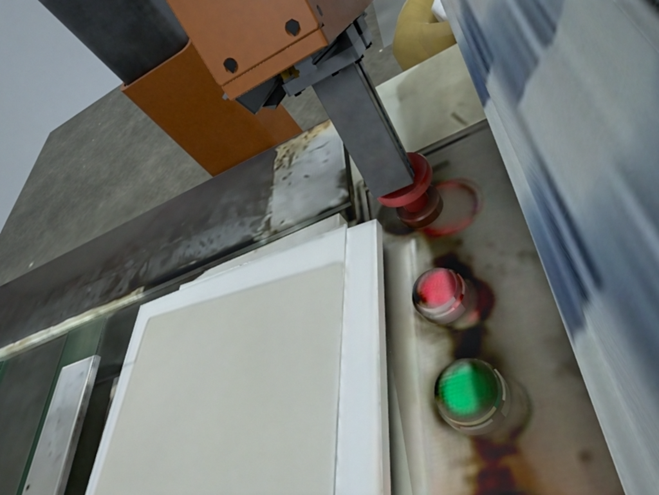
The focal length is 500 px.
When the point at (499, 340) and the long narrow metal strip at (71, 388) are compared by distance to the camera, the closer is the point at (499, 340).
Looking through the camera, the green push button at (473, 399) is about 21.6 centimeters away.
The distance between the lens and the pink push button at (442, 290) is 25.4 centimeters.
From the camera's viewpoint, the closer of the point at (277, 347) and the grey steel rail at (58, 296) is the point at (277, 347).
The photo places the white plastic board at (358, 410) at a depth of 23.1 centimeters.
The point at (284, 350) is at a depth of 27.1 centimeters.
